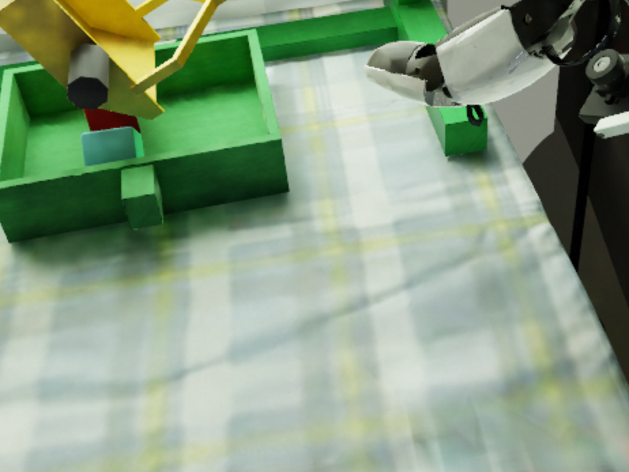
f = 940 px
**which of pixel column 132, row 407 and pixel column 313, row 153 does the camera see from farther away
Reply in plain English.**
Pixel column 313, row 153 is deeper.

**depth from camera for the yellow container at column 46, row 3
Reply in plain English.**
About 0.457 metres.

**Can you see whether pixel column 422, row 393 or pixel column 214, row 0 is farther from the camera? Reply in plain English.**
Pixel column 214, row 0 is further away.

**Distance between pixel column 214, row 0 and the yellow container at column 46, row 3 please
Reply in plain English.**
I get 0.091 metres.

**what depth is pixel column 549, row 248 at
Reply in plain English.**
Looks like 0.485 metres.

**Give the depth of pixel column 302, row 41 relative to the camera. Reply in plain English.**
About 0.625 metres from the camera.

